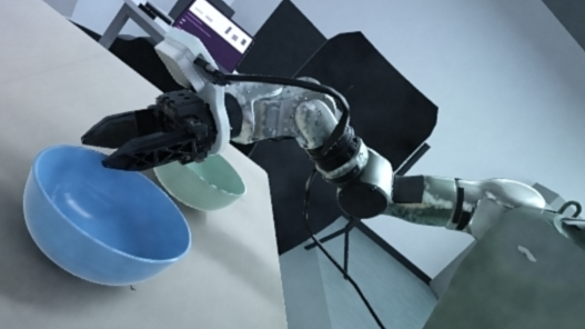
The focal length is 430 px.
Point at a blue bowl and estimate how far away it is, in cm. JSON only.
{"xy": [131, 248], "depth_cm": 38.7}
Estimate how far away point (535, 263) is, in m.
0.401
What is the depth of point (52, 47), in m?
0.659
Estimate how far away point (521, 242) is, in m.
0.434
